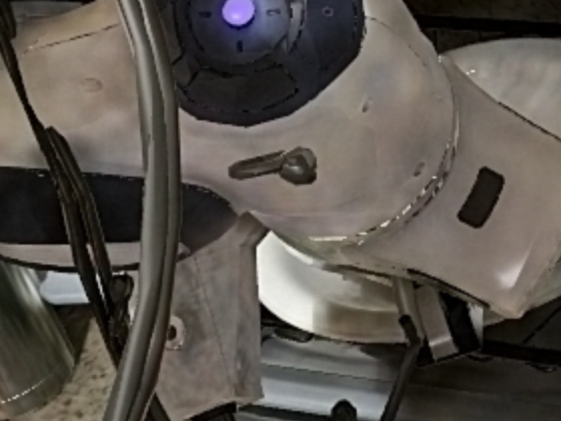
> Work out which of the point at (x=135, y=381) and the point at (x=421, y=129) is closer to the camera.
Between the point at (x=135, y=381) and the point at (x=421, y=129), the one more in the foreground is the point at (x=135, y=381).
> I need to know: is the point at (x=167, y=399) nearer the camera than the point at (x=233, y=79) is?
nope
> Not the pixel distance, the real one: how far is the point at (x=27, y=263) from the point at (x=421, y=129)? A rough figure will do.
The actual distance between the point at (x=27, y=263) and the point at (x=421, y=129) is close to 6 inches.
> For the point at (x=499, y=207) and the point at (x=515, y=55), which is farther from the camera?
From the camera's viewpoint, the farther of the point at (x=499, y=207) and the point at (x=515, y=55) is the point at (x=515, y=55).
